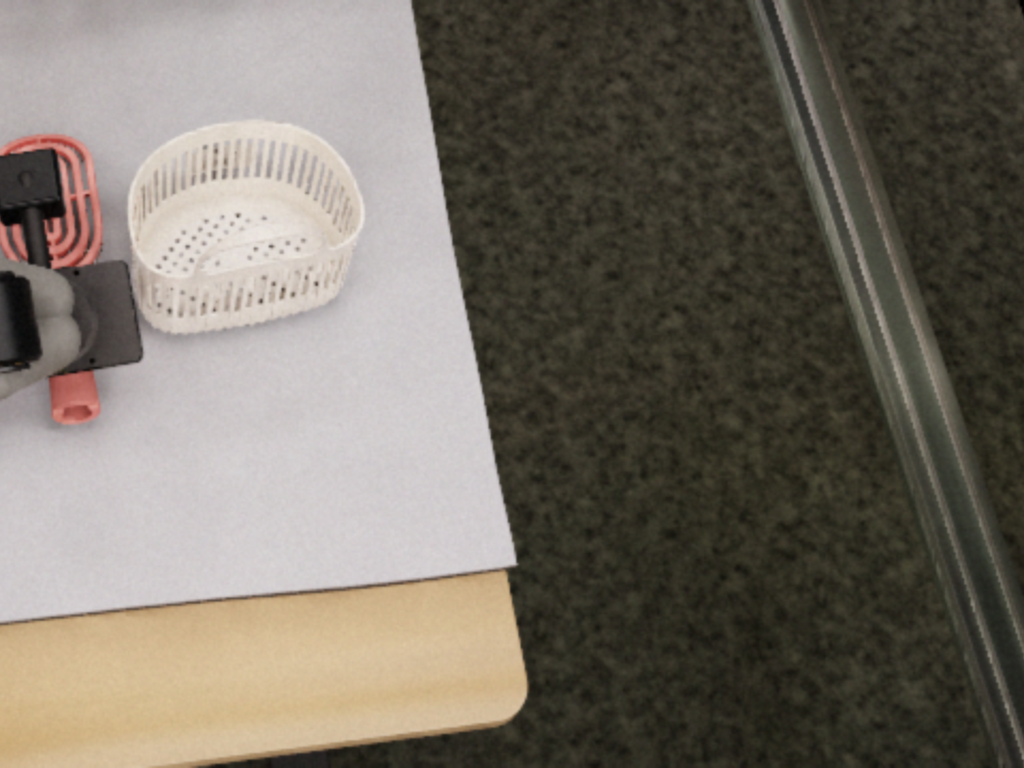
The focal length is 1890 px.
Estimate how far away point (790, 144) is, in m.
2.323
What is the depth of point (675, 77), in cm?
233.7
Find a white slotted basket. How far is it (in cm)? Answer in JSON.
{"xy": [199, 201], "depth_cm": 138.6}
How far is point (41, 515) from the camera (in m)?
1.283
